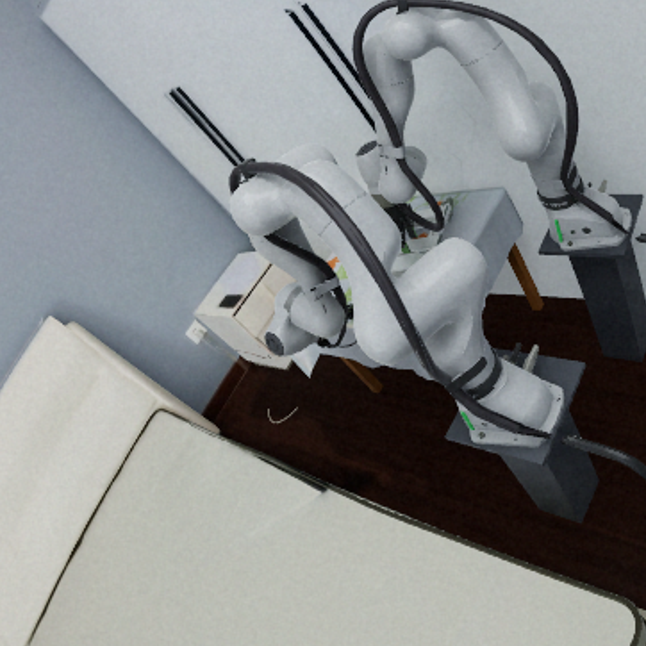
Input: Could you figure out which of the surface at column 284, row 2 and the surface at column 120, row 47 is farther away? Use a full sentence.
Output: Checking the surface at column 284, row 2 against the surface at column 120, row 47, the farther from the camera turns out to be the surface at column 120, row 47.
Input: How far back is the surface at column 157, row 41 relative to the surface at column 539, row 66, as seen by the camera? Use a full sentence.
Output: Measured from the camera, the surface at column 157, row 41 sits behind the surface at column 539, row 66 by 63 cm.
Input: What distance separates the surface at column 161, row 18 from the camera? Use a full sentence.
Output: Looking through the camera, the surface at column 161, row 18 is about 163 cm away.
